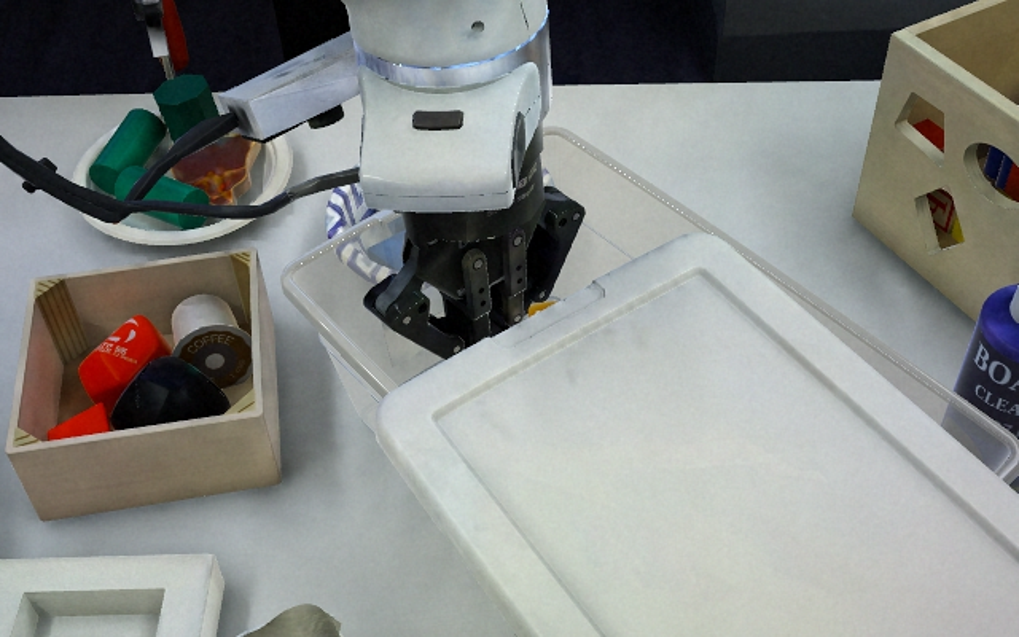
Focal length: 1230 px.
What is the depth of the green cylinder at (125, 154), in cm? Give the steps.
Real span ≈ 6.6 cm
Edges: (101, 189), (154, 114)
Span in the image = √((154 - 101)² + (189 - 114)²) = 92 px
Depth = focal length × real span / span in the image = 1230 × 6.6 / 92 = 88.2 cm
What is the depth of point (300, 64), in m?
0.61
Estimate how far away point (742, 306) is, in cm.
58.9
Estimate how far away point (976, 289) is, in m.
0.74
